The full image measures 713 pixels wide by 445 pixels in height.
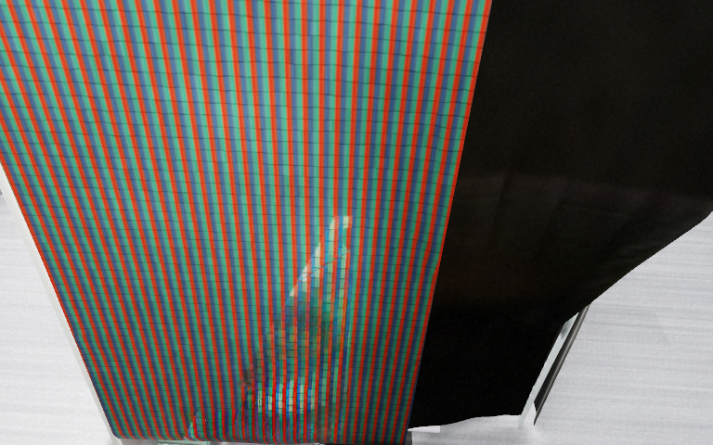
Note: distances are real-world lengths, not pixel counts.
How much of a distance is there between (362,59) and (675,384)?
2.594 metres

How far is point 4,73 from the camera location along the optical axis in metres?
1.342

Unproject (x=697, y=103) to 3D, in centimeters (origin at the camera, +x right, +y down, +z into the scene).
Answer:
(86.1, -30.1, 145.0)

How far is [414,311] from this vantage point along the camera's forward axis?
1873mm

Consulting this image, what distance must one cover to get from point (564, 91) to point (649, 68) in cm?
20.3

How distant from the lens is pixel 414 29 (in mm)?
1269

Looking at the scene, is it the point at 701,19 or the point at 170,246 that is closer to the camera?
the point at 701,19

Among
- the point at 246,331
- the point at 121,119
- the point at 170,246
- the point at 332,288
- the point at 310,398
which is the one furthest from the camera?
the point at 310,398

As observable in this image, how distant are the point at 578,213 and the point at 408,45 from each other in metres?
0.821

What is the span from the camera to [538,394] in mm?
2751

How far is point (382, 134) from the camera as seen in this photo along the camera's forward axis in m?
1.446

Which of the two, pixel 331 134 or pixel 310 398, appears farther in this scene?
pixel 310 398

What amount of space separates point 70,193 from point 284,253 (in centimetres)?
61.1

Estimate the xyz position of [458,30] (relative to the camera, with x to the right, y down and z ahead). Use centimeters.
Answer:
(22.4, -42.4, 126.6)

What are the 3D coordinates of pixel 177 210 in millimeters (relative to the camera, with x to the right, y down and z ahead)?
(-500, -32, 1609)

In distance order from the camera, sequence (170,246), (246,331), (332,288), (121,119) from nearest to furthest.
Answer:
(121,119), (170,246), (332,288), (246,331)

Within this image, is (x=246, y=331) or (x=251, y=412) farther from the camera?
(x=251, y=412)

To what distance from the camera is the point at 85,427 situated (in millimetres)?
2613

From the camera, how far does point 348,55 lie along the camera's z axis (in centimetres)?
131.0

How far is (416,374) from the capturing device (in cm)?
208.2

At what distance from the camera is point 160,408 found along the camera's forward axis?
223.6 centimetres

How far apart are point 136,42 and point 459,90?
29.41 inches

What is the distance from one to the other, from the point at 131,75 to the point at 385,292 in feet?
3.164
